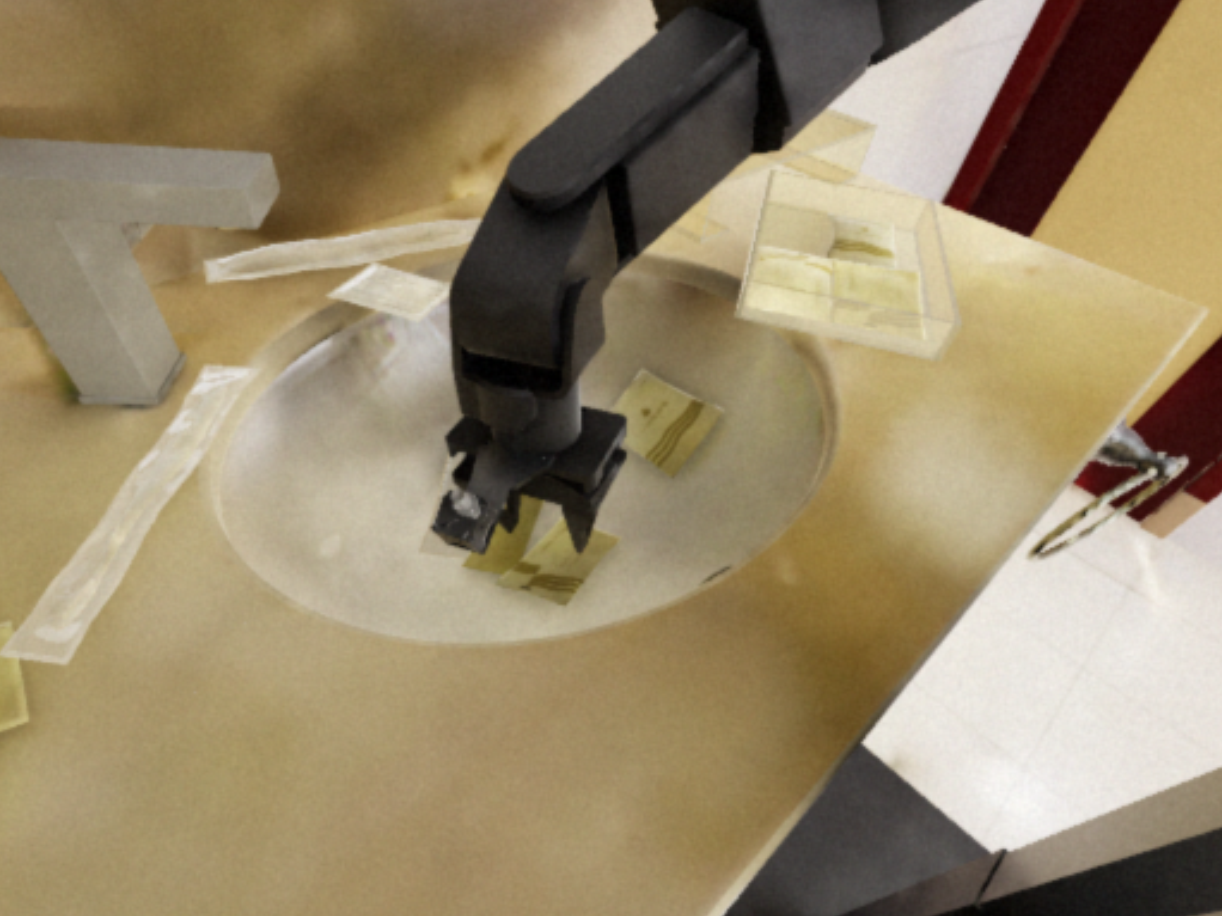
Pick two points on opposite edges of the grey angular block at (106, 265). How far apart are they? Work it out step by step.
Real size ≈ 14.1 cm
Opposite edges: (99, 403), (114, 143)
Size in pixels = √((114 - 99)² + (403 - 143)²) = 260 px
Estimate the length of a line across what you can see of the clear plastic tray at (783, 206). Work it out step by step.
Real size ≈ 15.6 cm
Opposite edges: (753, 241), (953, 284)
Size in pixels = √((953 - 753)² + (284 - 241)²) = 205 px
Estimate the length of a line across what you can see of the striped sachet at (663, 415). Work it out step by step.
Real size ≈ 6.9 cm
Opposite edges: (636, 451), (681, 392)
Size in pixels = √((681 - 636)² + (451 - 392)²) = 74 px
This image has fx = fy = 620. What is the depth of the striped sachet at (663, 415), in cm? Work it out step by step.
Depth = focal length × real size / size in pixels = 620 × 6.9 / 74 = 57.8 cm
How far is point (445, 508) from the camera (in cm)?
33.1
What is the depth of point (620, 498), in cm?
56.4
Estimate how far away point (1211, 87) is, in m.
1.10
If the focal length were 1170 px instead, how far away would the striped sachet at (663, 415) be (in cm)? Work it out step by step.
Depth = focal length × real size / size in pixels = 1170 × 6.9 / 74 = 109.1 cm
